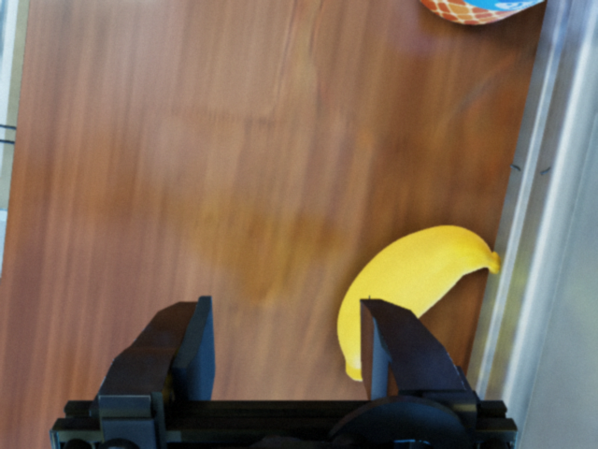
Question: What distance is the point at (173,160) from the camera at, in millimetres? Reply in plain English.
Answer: The camera sees the point at (173,160) at a depth of 241 millimetres.

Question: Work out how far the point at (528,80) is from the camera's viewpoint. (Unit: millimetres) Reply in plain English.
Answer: From the lens, the point at (528,80) is about 246 millimetres away.

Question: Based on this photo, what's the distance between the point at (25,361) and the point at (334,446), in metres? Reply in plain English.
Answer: Measured point to point, the point at (25,361) and the point at (334,446) are 0.185 metres apart.

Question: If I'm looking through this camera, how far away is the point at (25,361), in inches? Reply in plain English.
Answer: Relative to the camera, the point at (25,361) sits at a depth of 9.8 inches.

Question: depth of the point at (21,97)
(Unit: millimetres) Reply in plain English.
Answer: Relative to the camera, the point at (21,97) sits at a depth of 233 millimetres.

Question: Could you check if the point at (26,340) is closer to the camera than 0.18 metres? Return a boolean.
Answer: false

